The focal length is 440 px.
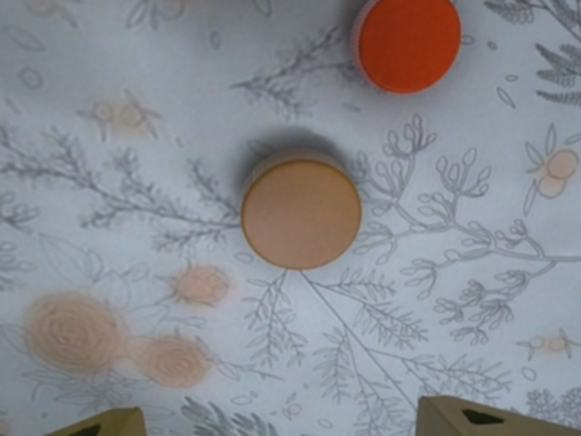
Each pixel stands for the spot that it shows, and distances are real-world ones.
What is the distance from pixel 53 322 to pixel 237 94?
0.115 m

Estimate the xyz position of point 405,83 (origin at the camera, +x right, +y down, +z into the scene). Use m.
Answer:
(0.033, -0.039, 0.127)

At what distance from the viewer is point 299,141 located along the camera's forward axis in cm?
14.4

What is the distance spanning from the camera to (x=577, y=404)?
20.3cm

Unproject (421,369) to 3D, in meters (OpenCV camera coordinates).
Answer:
(0.055, 0.064, 0.189)

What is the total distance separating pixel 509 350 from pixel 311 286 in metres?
0.090

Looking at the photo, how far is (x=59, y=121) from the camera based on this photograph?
5.34 inches

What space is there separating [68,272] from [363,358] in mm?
121

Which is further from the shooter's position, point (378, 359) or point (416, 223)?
point (378, 359)

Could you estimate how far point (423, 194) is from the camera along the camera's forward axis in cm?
15.5

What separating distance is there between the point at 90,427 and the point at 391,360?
0.443 ft

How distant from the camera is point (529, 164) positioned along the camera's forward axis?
0.502ft

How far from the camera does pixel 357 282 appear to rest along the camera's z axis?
16.9cm

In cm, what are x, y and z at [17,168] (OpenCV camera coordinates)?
(-9.2, -1.7, 14.1)

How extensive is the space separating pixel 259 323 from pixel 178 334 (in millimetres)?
33

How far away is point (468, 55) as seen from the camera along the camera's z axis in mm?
136

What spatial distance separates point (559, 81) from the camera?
14.2 cm

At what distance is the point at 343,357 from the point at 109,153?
0.121 m

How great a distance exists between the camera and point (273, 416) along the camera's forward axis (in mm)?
195
